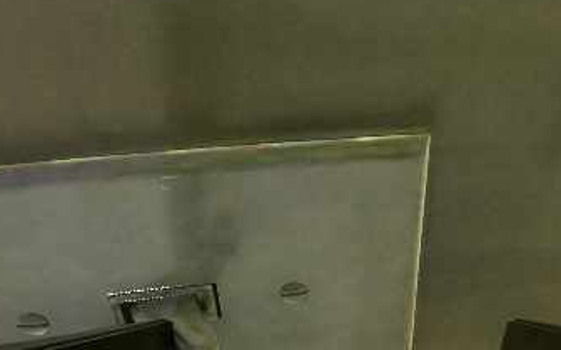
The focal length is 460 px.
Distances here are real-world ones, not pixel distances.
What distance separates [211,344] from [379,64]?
0.227 ft

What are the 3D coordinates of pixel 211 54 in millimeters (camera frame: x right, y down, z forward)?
(-12, -23, 87)

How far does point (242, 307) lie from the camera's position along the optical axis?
0.114m

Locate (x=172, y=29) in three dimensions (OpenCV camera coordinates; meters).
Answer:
(-0.019, -0.026, 0.085)

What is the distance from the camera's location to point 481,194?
0.104 metres

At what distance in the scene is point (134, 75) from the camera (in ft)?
0.290

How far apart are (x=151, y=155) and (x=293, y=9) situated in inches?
1.57

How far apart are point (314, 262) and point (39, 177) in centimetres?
6.0

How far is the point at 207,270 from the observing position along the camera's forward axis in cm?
10.8

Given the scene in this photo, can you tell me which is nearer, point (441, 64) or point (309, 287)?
point (441, 64)

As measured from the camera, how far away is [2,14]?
83 millimetres

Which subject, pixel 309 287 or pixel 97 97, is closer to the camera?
pixel 97 97

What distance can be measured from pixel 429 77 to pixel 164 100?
0.173 feet

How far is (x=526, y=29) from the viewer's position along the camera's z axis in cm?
8.6

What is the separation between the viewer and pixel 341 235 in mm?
103

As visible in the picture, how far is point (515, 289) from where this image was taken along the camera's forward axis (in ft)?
0.389

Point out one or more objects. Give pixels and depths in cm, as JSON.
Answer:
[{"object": "light switch toggle", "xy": [199, 335], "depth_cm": 10.1}]
